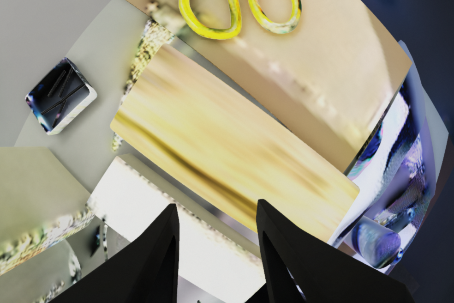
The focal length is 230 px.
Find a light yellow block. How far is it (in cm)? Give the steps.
Position in the image: (215, 141)
Opposite edges: (204, 199), (266, 113)
Size in the image = √((266 − 204)² + (199 − 113)²) = 106 px
Real size ≈ 7.1 cm
Depth = focal length × real size ÷ size in the image = 230 × 7.1 ÷ 106 = 15.4 cm
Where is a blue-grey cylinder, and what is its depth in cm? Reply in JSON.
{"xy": [406, 217], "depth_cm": 42.6}
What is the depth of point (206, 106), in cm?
15.0
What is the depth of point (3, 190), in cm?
9.4
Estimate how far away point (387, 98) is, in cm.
18.6
